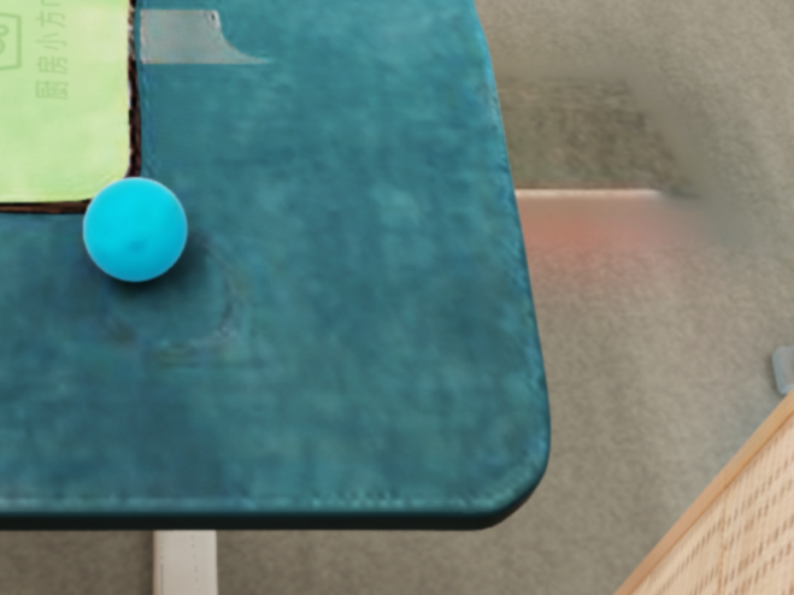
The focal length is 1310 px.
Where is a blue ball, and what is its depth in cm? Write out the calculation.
Location: (137, 229)
Edges: (134, 177), (134, 281)
Size in pixels = 281 − 177 = 104 px
Actual size ≈ 6.3 cm
Depth = focal length × actual size / size in pixels = 1310 × 6.3 / 104 = 79.4 cm
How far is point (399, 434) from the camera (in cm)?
77.3
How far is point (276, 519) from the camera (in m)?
0.745
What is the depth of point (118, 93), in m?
0.911
